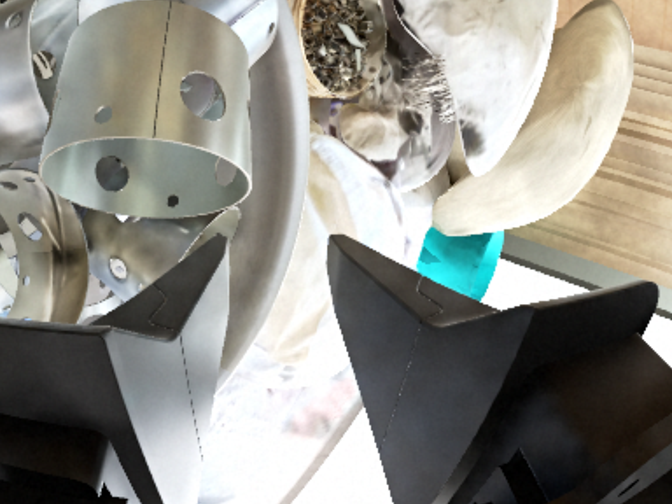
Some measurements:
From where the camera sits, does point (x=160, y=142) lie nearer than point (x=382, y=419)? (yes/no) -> No
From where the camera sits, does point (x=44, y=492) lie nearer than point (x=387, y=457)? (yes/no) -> Yes
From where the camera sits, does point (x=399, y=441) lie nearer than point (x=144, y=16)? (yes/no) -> Yes
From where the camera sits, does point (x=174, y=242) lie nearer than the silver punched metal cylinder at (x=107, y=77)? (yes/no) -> No
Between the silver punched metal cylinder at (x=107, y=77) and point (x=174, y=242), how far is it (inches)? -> Straight line: 4.5 inches.
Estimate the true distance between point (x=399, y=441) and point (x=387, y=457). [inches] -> The distance is about 0.3 inches.
